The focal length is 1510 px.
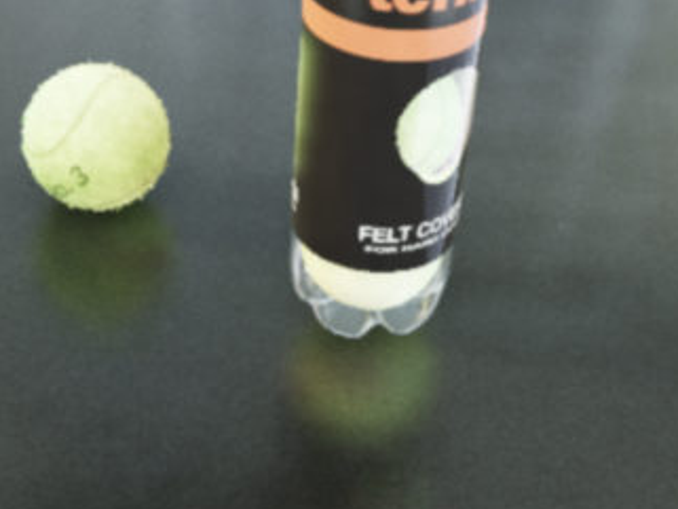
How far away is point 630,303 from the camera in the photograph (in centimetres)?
69.4

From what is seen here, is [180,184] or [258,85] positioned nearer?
[180,184]

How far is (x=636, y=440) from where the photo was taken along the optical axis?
62.0 cm

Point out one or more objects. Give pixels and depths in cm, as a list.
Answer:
- green ball [104, 123]: 68.3 cm

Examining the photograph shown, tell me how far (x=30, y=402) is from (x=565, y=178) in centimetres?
30.6

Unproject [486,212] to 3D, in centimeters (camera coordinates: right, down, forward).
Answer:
(7.3, -2.1, 74.5)

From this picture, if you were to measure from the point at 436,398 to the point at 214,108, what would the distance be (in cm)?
24.6

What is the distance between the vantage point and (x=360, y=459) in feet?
1.97

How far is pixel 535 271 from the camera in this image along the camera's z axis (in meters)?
0.71

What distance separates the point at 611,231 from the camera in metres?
0.74

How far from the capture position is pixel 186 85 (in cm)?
82.4

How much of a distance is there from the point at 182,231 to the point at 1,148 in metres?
0.12

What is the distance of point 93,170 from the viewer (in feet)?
2.25

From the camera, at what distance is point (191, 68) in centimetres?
83.9

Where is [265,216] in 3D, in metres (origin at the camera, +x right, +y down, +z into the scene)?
(-0.036, -0.018, 0.730)

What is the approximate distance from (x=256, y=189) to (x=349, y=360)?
0.13m
